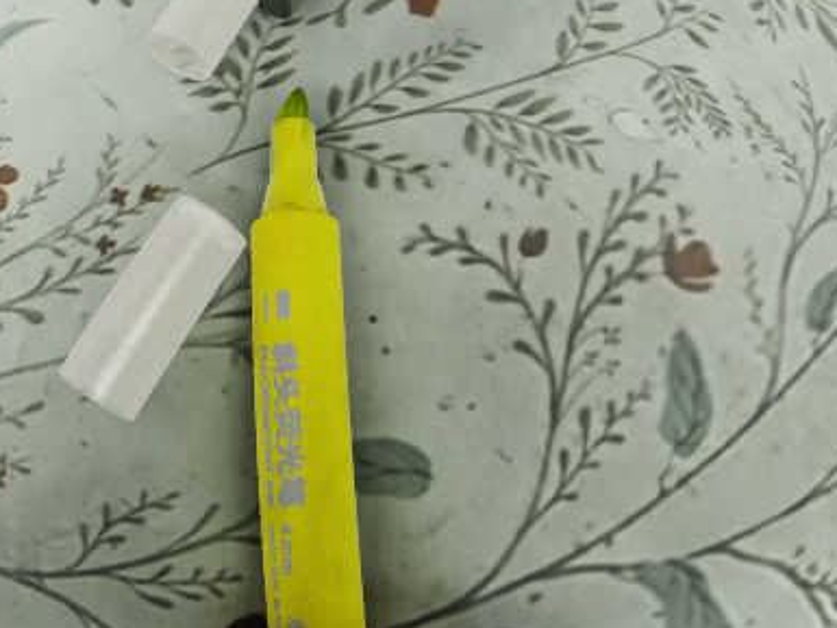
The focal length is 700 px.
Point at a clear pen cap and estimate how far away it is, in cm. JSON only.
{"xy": [172, 298], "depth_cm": 10.7}
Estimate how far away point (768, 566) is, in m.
0.113
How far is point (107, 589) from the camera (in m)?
0.106
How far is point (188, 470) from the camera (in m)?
0.113
